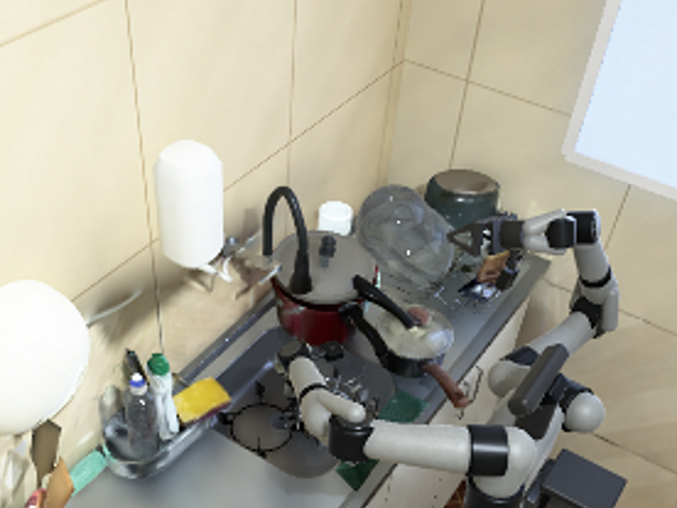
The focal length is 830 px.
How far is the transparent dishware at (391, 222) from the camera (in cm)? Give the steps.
Real size ≈ 18.7 cm
Endpoints: (356, 222), (434, 222)
Apparent size = 434 - 356 = 78 px
Depth = focal length · real size / apparent size = 830 · 18.7 / 78 = 199.0 cm
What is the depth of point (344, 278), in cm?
196.6
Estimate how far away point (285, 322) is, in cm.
201.7
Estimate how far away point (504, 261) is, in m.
2.172
